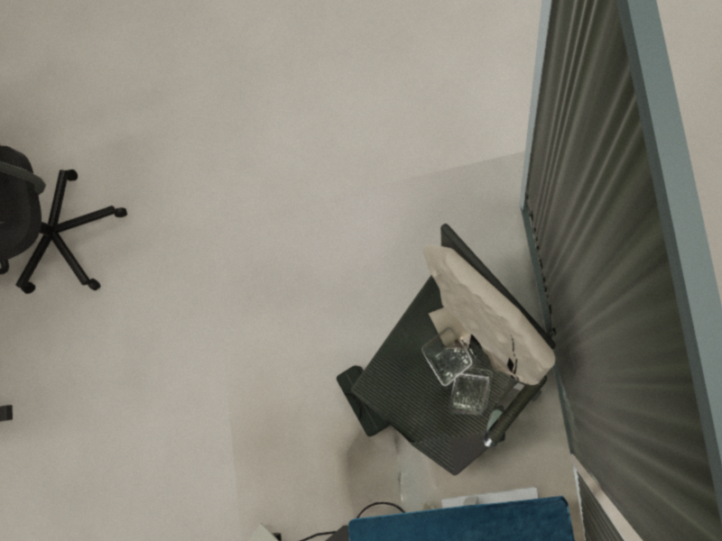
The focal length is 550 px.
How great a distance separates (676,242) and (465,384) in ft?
4.52

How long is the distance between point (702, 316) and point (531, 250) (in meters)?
1.75

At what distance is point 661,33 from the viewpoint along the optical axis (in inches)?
19.05

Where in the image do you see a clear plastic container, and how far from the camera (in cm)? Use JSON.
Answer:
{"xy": [428, 344], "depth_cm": 180.8}

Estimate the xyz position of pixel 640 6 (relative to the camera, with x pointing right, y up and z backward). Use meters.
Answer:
(0.255, 0.240, -0.494)

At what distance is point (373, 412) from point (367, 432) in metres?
0.08

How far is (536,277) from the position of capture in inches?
82.87

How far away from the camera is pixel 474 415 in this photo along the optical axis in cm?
174.0

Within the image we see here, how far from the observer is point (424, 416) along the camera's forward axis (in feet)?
5.84

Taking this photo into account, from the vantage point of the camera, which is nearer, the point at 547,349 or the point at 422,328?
the point at 547,349

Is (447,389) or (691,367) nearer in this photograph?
(691,367)

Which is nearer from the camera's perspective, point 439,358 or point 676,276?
point 676,276

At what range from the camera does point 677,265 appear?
1.487 feet

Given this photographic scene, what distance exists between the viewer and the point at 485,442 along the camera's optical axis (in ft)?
4.91

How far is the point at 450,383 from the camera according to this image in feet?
5.84

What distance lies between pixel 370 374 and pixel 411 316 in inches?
9.51

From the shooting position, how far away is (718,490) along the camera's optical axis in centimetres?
42.2

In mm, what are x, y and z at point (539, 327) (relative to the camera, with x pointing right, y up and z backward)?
(434, -140, -1307)
